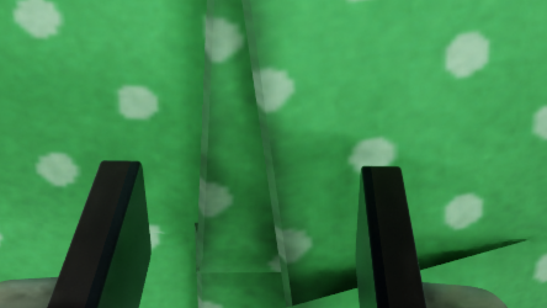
Question: How much more depth does pixel (x=227, y=139) have than pixel (x=334, y=20)?
A) 0.6 cm B) 2.1 cm C) 4.1 cm D) 1.1 cm
Answer: B

Question: Work out which of pixel (x=247, y=94) and pixel (x=4, y=164) is closer to the camera.
A) pixel (x=247, y=94) B) pixel (x=4, y=164)
Answer: A

Question: Tell me the distance from the viewpoint to pixel (x=498, y=77).
A) 15.0 cm B) 1.6 cm C) 3.3 cm D) 7.1 cm
Answer: A

